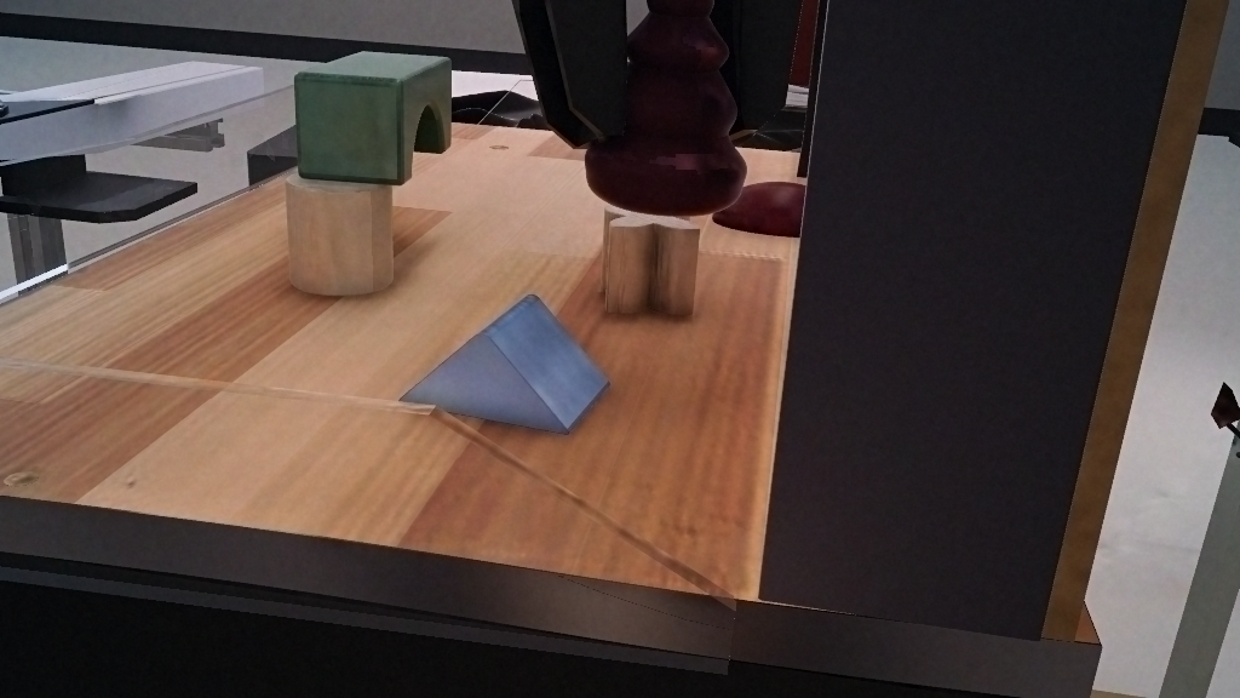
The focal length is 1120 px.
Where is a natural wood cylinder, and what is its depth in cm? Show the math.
Position in the image: (337, 223)
Opposite edges: (338, 181), (340, 295)
Size in the image = √((340 - 338)² + (295 - 181)²) = 114 px
Physical size ≈ 3.1 cm
Depth = focal length × physical size / size in the image = 1120 × 3.1 / 114 = 30.5 cm
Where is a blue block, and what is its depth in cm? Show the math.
Position in the image: (486, 382)
Opposite edges: (465, 344), (535, 428)
Size in the image = √((535 - 465)² + (428 - 344)²) = 109 px
Physical size ≈ 2.3 cm
Depth = focal length × physical size / size in the image = 1120 × 2.3 / 109 = 23.6 cm
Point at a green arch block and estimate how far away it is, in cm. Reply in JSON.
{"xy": [375, 116], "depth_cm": 30.0}
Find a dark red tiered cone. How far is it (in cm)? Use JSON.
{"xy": [692, 101], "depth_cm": 21.7}
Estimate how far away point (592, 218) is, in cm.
40.6
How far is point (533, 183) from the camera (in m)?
0.452
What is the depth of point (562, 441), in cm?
23.3
